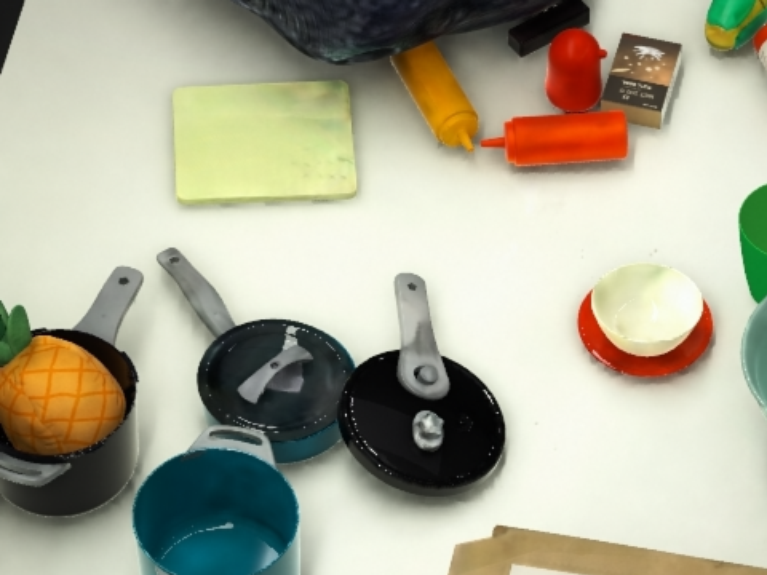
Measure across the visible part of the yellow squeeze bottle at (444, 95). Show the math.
Real size: about 3.6 cm
Opposite edges: (420, 110), (460, 86)
Size in the image = sqrt((460 - 420)^2 + (110 - 86)^2) = 47 px
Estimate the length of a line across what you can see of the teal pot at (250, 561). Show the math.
Real size: about 11.3 cm
Opposite edges: (134, 537), (298, 529)
Size in the image = sqrt((298 - 134)^2 + (537 - 529)^2) = 164 px
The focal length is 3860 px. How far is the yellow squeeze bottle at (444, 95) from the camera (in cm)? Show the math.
Depth = focal length * real size / size in the image = 3860 * 3.6 / 47 = 295.7 cm
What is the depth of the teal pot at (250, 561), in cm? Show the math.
Depth = focal length * real size / size in the image = 3860 * 11.3 / 164 = 266.0 cm
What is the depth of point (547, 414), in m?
2.800
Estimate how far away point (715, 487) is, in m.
2.765
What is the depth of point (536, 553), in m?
2.583
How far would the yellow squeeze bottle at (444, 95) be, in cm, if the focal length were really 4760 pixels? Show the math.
Depth = focal length * real size / size in the image = 4760 * 3.6 / 47 = 364.6 cm
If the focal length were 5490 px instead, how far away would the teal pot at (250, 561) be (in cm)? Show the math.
Depth = focal length * real size / size in the image = 5490 * 11.3 / 164 = 378.3 cm
